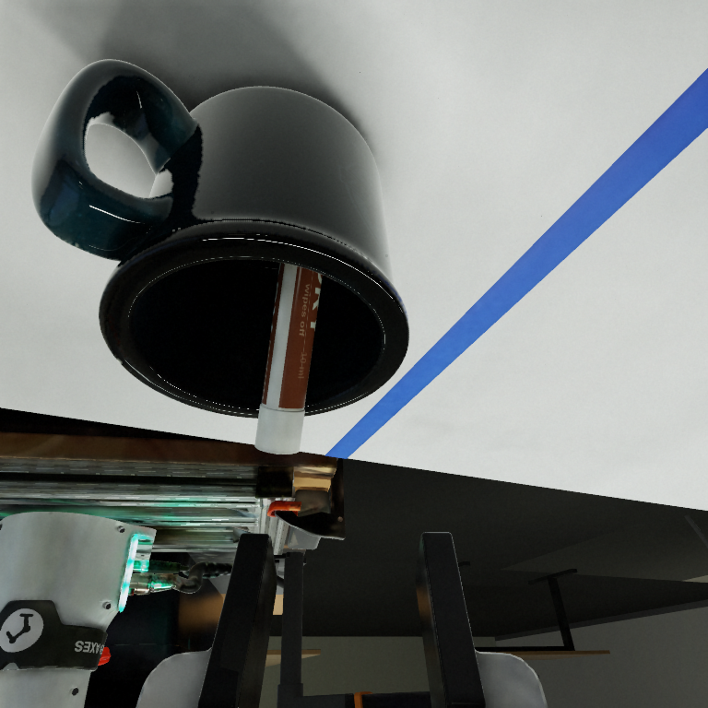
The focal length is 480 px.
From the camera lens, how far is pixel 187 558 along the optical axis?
32.95 inches

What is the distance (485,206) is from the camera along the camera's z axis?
0.235 meters

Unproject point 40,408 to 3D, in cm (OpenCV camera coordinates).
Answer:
(-24.5, 4.3, 37.6)

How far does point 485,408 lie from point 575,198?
209 millimetres

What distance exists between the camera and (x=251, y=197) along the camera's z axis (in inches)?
5.51

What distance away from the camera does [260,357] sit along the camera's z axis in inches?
8.49

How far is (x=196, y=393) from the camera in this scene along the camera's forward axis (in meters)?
0.192

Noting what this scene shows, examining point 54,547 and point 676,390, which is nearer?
point 676,390

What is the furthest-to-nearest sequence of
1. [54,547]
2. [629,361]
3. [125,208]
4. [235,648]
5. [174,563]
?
[174,563]
[54,547]
[629,361]
[125,208]
[235,648]

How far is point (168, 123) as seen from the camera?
0.170 metres

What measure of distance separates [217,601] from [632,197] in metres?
1.179

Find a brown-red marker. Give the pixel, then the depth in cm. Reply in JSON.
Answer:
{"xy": [304, 288], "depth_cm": 18.3}

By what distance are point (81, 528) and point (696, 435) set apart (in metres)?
0.633

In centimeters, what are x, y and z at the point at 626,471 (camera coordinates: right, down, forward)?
(30.3, 13.1, 53.6)

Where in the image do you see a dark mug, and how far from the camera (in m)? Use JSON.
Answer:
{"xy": [271, 201], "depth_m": 0.140}

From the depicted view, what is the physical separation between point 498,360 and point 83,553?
18.54 inches

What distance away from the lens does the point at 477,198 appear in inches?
9.08

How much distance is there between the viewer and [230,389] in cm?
20.2

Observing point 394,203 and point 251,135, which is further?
point 394,203
